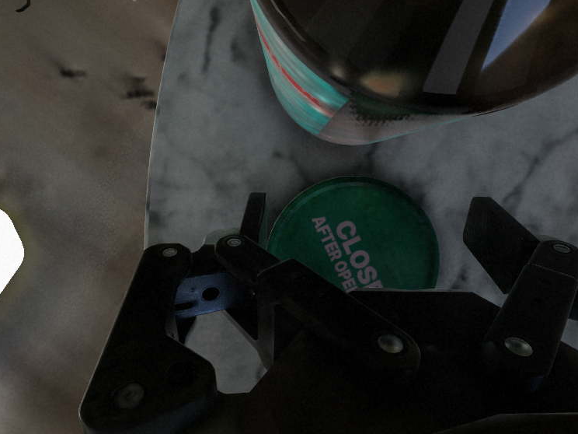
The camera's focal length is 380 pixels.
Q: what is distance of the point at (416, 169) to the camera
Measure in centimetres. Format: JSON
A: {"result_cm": 19}
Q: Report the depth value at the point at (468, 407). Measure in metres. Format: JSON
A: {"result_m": 0.07}
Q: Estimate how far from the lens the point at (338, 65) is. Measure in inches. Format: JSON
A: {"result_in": 3}
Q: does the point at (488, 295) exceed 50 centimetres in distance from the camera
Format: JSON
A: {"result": false}
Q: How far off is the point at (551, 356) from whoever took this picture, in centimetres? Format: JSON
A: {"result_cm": 8}
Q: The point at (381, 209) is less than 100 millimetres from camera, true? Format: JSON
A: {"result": false}
